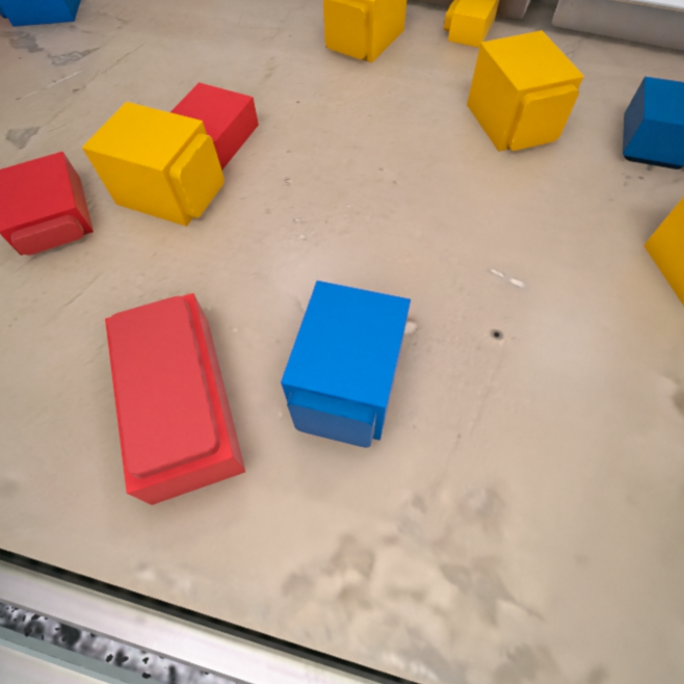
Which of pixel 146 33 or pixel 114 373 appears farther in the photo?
pixel 146 33

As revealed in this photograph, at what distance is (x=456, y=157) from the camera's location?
22.9cm

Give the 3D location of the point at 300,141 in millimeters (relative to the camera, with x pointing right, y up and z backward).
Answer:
(-21, 102, -237)

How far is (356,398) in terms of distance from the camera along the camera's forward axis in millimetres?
135

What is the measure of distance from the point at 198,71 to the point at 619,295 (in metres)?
0.251

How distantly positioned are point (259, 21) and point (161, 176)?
17.3cm

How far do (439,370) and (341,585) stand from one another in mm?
80

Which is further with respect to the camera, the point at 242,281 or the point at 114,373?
the point at 242,281

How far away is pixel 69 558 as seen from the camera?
0.145 metres

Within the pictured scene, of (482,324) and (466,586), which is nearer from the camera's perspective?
(466,586)

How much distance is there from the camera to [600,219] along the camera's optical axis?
0.207 m

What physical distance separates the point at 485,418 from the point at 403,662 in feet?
0.259

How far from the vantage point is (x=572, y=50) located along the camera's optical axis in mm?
270

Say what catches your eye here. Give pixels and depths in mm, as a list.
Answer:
- yellow toy brick [529, 93]: 205 mm
- red toy brick [184, 416]: 142 mm

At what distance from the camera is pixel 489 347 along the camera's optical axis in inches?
7.00

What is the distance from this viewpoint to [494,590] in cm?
13.9

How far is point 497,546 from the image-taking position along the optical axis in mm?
144

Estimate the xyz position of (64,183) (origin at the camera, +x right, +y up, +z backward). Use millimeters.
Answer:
(-121, 69, -204)
